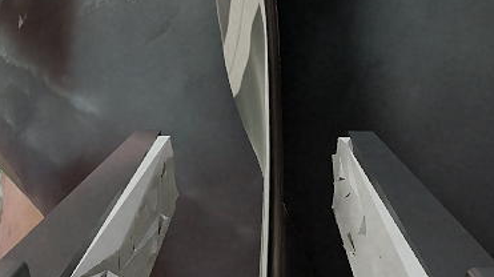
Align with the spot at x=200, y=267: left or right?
left
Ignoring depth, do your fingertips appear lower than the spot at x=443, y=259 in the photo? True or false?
False
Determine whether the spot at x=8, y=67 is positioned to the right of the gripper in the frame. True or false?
False
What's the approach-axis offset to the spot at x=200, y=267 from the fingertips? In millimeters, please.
41
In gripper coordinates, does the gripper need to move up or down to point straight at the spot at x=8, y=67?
down
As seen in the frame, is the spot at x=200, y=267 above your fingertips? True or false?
False
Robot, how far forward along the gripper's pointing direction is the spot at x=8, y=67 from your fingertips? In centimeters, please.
17.3
